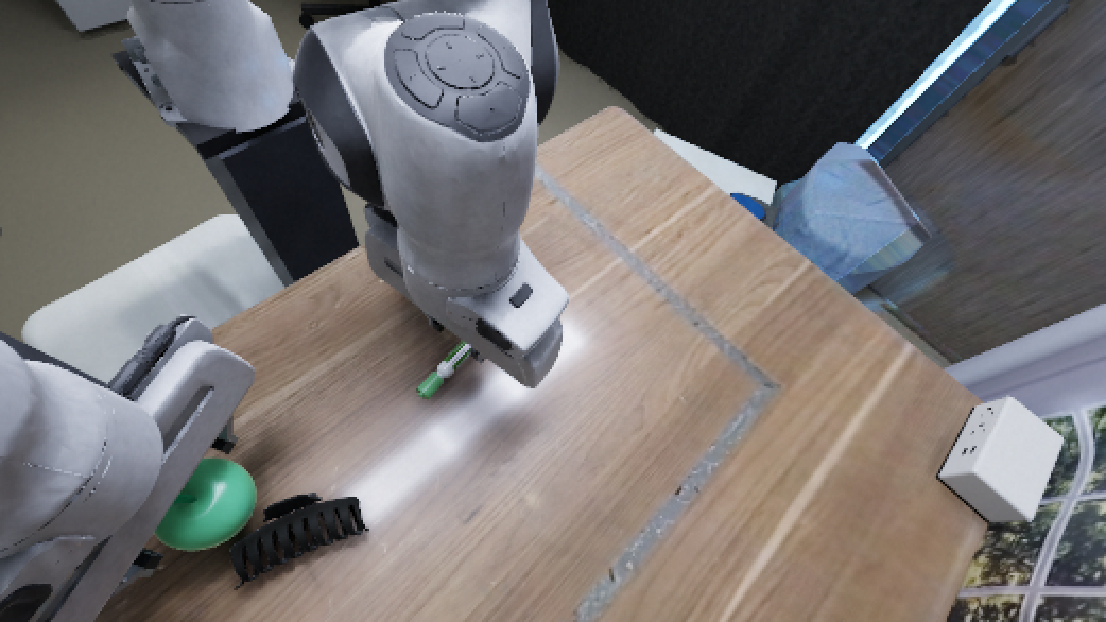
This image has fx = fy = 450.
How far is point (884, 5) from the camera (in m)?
1.27
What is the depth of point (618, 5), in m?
1.83
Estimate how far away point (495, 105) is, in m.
0.21
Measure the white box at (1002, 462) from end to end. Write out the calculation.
Actual size ~ 14.0 cm
Edge pixels: (975, 513), (1030, 412)
Size in pixels = sqrt((1030 - 975)**2 + (513 - 412)**2) = 115 px
